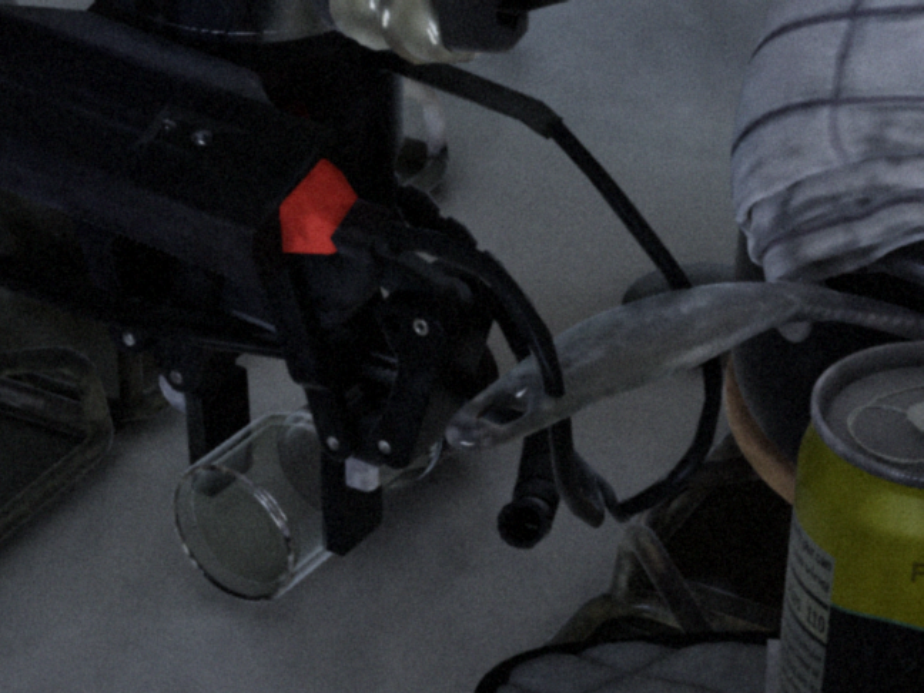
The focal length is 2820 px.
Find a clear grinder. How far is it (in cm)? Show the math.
Location: (273, 476)
Endpoints: (232, 436), (281, 594)
Size in pixels = sqrt((281 - 232)**2 + (594 - 436)**2) = 165 px
Real size ~ 4.9 cm
Depth = focal length * real size / size in pixels = 2820 * 4.9 / 165 = 83.7 cm
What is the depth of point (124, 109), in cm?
68.5
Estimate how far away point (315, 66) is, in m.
0.718
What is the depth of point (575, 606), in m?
0.849
